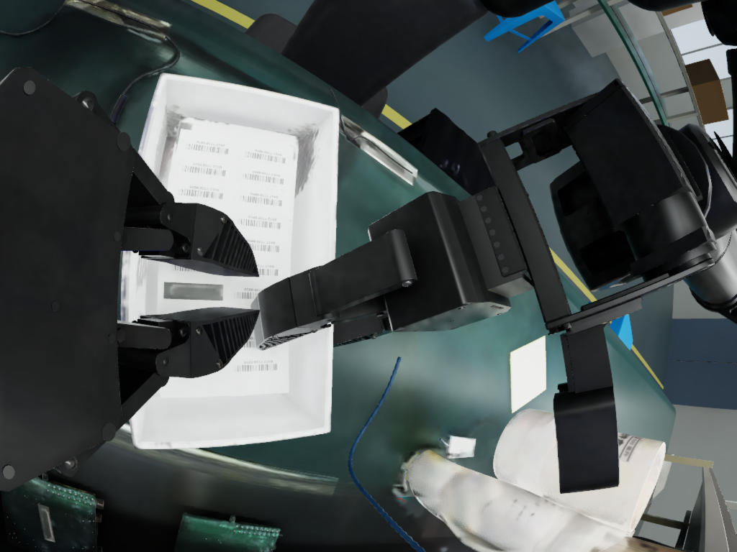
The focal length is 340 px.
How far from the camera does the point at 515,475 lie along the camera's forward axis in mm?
242

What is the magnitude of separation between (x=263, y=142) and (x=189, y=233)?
14.0 centimetres

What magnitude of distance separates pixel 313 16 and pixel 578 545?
2.117 feet

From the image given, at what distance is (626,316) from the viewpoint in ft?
4.905

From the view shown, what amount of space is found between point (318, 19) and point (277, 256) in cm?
37.8

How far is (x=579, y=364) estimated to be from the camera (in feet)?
0.399

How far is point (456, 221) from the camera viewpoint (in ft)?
0.490

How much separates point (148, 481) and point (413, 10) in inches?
22.52

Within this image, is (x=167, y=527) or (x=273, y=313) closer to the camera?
(x=273, y=313)

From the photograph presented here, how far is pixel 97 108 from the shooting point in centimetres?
6.7

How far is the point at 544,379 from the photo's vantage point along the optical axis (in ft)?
1.648

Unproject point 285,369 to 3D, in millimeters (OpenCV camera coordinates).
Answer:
(-59, 66, 233)

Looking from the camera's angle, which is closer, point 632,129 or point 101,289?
point 101,289

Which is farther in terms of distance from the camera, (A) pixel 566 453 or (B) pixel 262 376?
(B) pixel 262 376

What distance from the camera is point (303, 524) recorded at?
28.6cm

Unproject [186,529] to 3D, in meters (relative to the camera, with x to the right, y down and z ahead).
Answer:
(-0.153, 0.214, 0.207)

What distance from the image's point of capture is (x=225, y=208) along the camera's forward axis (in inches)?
8.47
